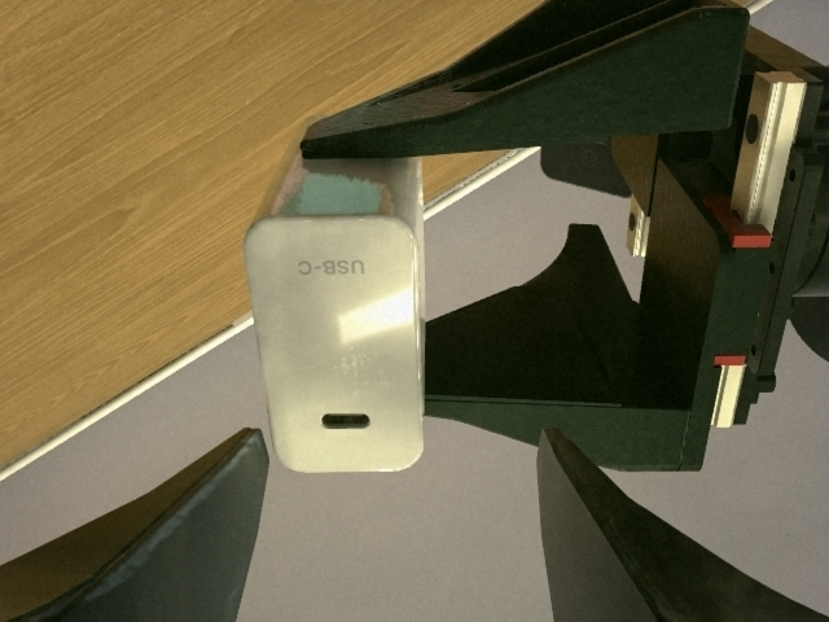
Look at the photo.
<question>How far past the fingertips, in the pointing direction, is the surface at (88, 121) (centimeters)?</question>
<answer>The surface at (88, 121) is 25.3 centimeters ahead.</answer>
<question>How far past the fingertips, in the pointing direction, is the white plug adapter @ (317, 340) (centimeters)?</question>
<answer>The white plug adapter @ (317, 340) is 0.7 centimeters ahead.</answer>
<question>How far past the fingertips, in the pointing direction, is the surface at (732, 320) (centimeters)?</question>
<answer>The surface at (732, 320) is 3.0 centimeters ahead.</answer>
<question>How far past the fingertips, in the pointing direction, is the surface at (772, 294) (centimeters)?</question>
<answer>The surface at (772, 294) is 3.3 centimeters ahead.</answer>
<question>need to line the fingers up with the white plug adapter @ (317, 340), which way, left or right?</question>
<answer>Hmm, left.</answer>
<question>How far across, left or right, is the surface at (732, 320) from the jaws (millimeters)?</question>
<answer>About 68 millimeters right.</answer>
